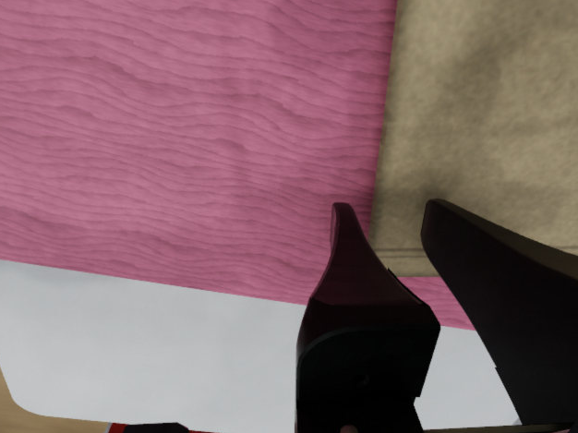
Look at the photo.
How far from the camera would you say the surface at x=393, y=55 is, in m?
About 0.097 metres.
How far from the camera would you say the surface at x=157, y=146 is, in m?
About 0.119 metres.
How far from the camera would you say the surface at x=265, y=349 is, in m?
About 0.322 metres.
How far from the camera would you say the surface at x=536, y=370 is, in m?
About 0.081 metres.
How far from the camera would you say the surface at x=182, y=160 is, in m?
About 0.123 metres.
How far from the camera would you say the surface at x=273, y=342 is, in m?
About 0.316 metres.
